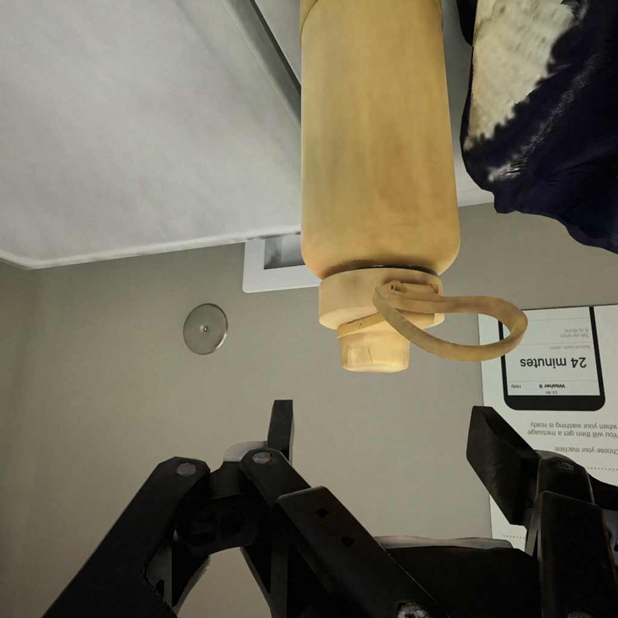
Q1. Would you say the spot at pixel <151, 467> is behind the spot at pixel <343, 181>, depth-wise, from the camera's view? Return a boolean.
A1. True

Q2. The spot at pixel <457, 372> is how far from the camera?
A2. ~70 cm.

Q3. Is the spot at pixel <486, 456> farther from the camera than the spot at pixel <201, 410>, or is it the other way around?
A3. The spot at pixel <201, 410>.

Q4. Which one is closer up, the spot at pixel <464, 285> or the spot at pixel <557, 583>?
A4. The spot at pixel <557, 583>.

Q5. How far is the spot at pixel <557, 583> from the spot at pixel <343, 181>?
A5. ~19 cm.

